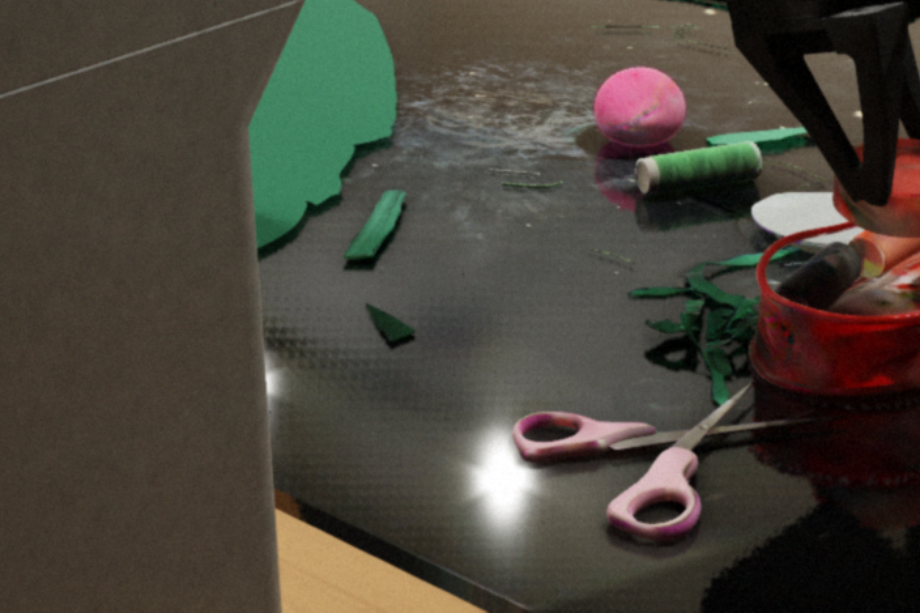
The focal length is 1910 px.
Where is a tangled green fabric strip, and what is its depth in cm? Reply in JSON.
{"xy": [742, 307], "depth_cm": 73.6}
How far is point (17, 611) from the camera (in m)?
0.422
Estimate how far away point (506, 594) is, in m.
0.581
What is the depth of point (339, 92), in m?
0.940
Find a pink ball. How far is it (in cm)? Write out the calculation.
Location: (639, 118)
Edge pixels: (592, 106), (687, 106)
Span in pixels = 687 - 592 = 95 px
True span: about 4.5 cm
Depth = focal length * true span / span in pixels = 1910 * 4.5 / 95 = 90.5 cm
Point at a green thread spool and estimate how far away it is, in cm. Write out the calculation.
Location: (748, 164)
Edge pixels: (636, 178), (761, 158)
Span in pixels = sqrt((761 - 636)^2 + (178 - 158)^2) = 127 px
True span: about 5.8 cm
Depth = focal length * true span / span in pixels = 1910 * 5.8 / 127 = 87.2 cm
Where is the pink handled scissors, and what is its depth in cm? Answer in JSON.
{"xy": [650, 490], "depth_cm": 62.3}
